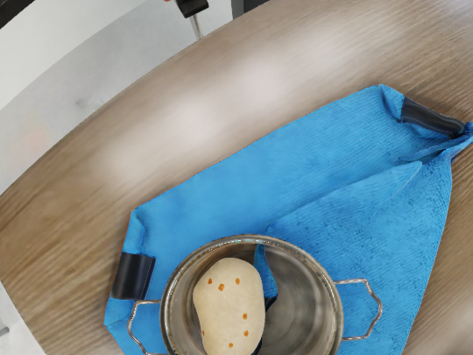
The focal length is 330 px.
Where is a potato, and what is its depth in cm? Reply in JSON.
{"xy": [220, 298], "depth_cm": 16.1}
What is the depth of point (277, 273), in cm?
19.1
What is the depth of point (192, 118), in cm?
20.1
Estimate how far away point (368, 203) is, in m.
0.184
